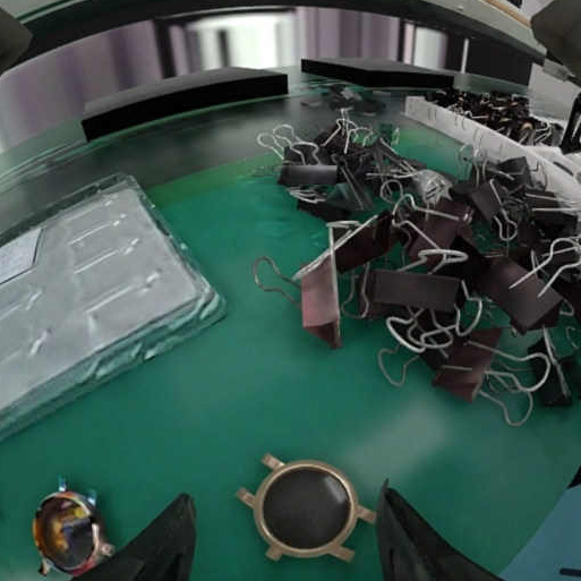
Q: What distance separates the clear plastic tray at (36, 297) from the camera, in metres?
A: 0.175 m
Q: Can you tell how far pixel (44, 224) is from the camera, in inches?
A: 9.6 in
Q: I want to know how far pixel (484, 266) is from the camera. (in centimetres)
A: 15.0 cm
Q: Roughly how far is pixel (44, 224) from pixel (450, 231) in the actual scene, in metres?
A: 0.339 m
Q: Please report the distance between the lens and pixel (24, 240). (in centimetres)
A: 22.6 cm
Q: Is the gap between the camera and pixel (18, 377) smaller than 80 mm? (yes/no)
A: no
